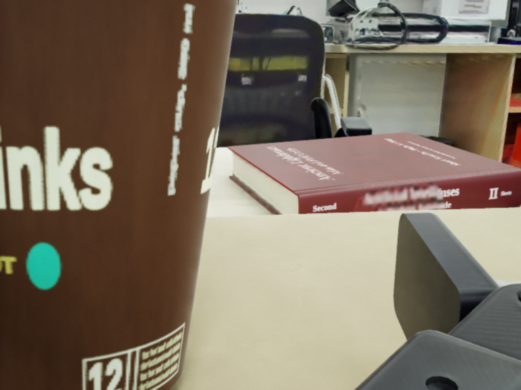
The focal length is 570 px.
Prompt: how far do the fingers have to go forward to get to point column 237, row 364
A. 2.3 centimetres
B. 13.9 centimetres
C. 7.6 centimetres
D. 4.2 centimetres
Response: A. 2.3 centimetres

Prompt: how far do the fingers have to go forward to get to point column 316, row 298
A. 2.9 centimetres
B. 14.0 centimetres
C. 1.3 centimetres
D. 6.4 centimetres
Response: D. 6.4 centimetres

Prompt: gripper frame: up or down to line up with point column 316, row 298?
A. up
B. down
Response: B. down

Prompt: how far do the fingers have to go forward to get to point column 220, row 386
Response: 1.3 centimetres

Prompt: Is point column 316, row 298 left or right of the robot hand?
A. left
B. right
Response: B. right

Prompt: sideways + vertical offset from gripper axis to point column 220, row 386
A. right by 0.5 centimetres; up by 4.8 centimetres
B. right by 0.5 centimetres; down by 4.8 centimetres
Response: B. right by 0.5 centimetres; down by 4.8 centimetres

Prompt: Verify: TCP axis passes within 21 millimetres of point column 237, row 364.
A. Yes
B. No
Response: B. No

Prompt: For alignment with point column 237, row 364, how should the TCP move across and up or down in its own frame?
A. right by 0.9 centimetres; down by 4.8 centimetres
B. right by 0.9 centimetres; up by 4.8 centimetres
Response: A. right by 0.9 centimetres; down by 4.8 centimetres

